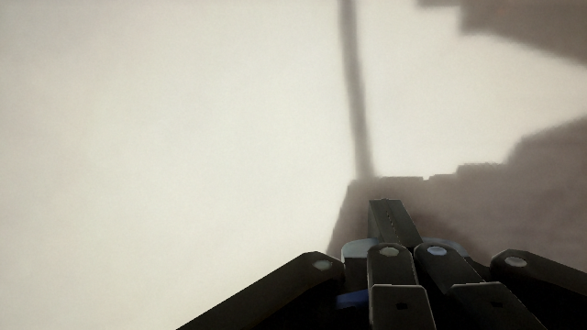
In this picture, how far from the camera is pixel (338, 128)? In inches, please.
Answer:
7.8 inches.
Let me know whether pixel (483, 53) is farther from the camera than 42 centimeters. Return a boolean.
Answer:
False
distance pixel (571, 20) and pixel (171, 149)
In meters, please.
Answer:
0.195 meters.
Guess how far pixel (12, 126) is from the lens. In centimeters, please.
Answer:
20.4 centimeters.
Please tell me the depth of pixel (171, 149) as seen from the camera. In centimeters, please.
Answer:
19.6 centimeters.
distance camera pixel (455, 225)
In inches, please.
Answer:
7.0 inches.
